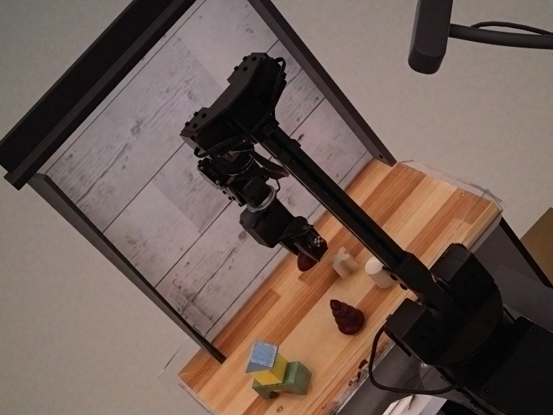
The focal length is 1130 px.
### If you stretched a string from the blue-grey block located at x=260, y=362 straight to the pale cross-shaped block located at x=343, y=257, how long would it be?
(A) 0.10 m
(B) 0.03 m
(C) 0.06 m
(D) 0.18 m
D

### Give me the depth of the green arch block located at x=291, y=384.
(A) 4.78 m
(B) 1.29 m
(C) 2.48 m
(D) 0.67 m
B

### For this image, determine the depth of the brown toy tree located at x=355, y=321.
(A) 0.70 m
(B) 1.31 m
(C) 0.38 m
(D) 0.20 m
B

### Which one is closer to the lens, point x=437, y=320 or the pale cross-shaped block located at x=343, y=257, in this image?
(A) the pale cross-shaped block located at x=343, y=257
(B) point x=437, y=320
B

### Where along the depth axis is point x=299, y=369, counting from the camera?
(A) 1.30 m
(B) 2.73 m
A

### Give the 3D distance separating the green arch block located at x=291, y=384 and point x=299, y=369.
0.02 m

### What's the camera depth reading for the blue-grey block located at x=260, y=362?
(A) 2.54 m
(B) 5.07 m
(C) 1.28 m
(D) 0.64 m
C

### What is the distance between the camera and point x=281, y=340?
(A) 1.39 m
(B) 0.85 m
A

